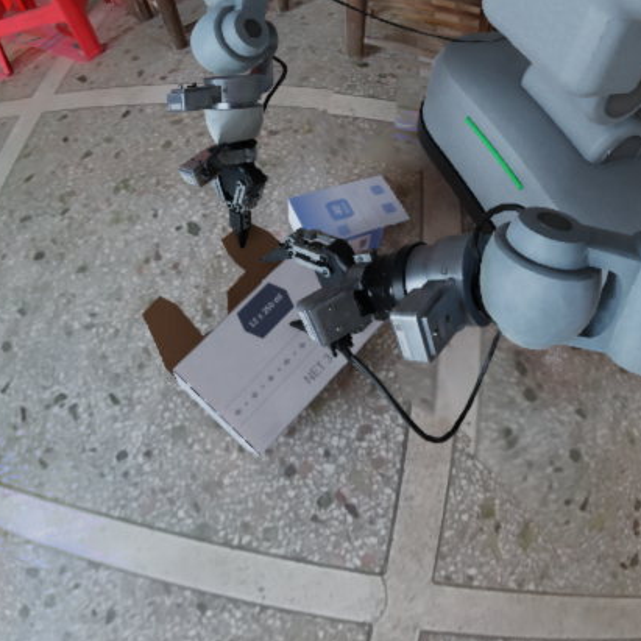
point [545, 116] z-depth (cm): 70
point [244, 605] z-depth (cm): 63
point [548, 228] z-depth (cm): 30
